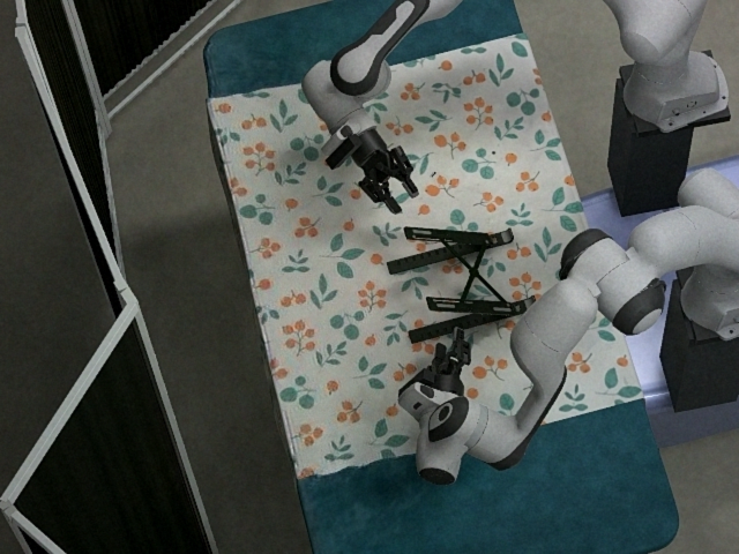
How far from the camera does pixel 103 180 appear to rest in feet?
17.383

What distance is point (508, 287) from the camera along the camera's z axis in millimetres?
4540

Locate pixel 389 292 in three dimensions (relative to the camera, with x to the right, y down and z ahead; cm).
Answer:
(4.2, 3.2, 454.8)

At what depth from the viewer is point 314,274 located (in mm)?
4575

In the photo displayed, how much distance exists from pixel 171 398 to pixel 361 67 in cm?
121.7

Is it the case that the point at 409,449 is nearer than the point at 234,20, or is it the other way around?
the point at 409,449

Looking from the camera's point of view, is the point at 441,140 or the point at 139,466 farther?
the point at 441,140

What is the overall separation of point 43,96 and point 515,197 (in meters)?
1.169

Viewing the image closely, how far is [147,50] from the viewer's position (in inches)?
216.26

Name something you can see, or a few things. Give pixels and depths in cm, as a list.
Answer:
- folding screen (113, 444): 392.9 cm
- black folding stand (465, 240): 453.2 cm

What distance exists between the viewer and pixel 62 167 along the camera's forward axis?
4386 millimetres

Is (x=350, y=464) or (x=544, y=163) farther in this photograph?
(x=544, y=163)

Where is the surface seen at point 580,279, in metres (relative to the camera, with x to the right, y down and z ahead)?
(0.383, 0.005, 3.973)

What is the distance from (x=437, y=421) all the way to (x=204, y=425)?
1237mm

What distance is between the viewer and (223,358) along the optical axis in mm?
5302

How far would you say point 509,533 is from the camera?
4.301 metres

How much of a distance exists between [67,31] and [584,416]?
155.3cm

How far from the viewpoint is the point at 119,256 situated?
5273mm
